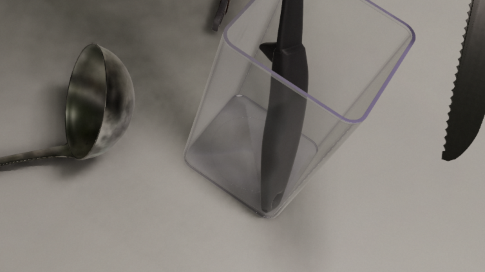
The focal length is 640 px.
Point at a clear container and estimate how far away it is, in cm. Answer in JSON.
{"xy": [274, 155], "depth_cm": 44.8}
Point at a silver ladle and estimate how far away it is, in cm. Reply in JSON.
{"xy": [109, 101], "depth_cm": 45.5}
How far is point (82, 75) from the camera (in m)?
0.526
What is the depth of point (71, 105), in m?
0.530
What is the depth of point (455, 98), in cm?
39.8
